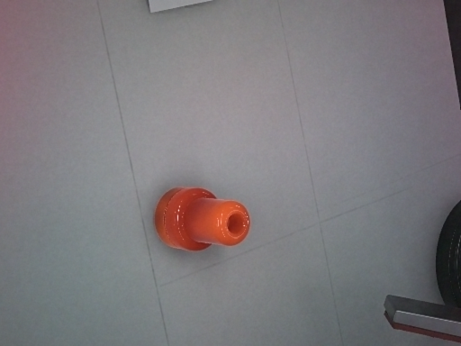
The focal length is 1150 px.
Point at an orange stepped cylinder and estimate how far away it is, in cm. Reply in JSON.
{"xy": [198, 230], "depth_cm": 44.8}
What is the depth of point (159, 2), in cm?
46.2
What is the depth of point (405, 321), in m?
0.43
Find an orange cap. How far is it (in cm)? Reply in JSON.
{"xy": [158, 214], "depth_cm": 46.3}
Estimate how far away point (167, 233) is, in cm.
45.9
